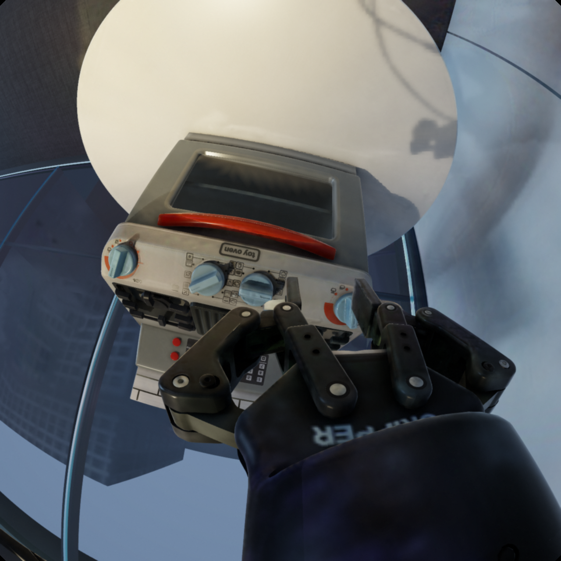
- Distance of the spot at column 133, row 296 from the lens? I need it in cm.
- 41.4 centimetres
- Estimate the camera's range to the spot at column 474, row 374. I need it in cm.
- 8.0 centimetres
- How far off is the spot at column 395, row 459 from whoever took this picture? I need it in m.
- 0.033 metres
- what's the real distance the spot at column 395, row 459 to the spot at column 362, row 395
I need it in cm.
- 4.5 centimetres
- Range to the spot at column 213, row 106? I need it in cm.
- 44.4 centimetres
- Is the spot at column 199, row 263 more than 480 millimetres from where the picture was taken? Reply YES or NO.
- NO
